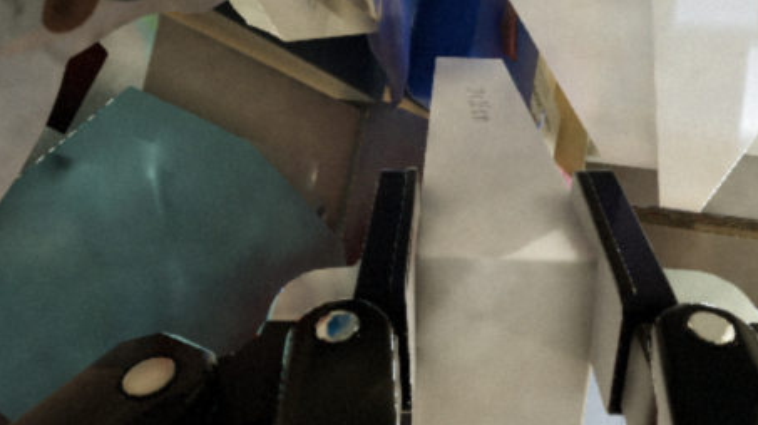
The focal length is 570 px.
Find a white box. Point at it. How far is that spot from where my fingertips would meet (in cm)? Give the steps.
Where the fingertips would meet: pixel (495, 215), depth ~ 11.0 cm
White box: pixel (497, 368), depth ~ 9.2 cm
Forward = object depth - fingertip depth = 9.2 - 11.0 = -1.8 cm
Right of the fingertips ~ -0.1 cm
Down from the fingertips ~ 2.3 cm
Distance = sqrt(forward**2 + right**2 + down**2) = sqrt((-1.8)**2 + (-0.1)**2 + 2.3**2) = 2.9 cm
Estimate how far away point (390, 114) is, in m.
0.29
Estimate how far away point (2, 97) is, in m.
0.10
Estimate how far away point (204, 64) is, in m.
0.19
